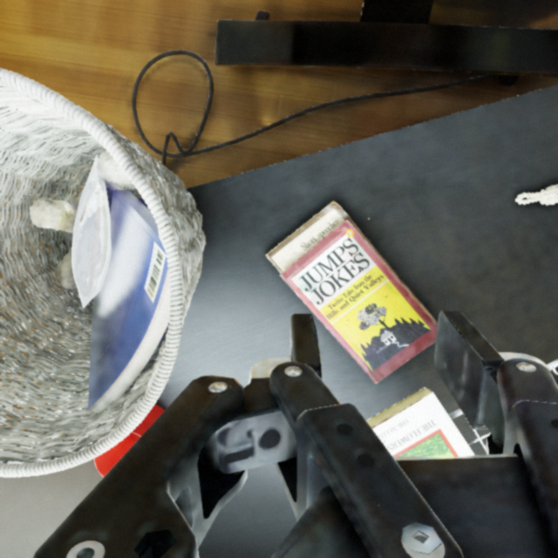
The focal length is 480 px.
1. Camera-to-yellow paperback book at pixel (349, 293) range in cm? No need to be exact. Return JSON.
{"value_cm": 56}
2. What is the distance that the fingertips are from the spot at (255, 175) in cm? No need to be exact. Return JSON.
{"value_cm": 43}
3. lateral delta fingertips to the spot at (10, 354)
Report lengths in cm. No need to be exact. Return JSON. Use signs: + is left.
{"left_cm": 29}
4. Please estimate the fingertips' distance from the spot at (112, 211). Report lengths in cm. No need to be exact. Return JSON.
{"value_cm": 41}
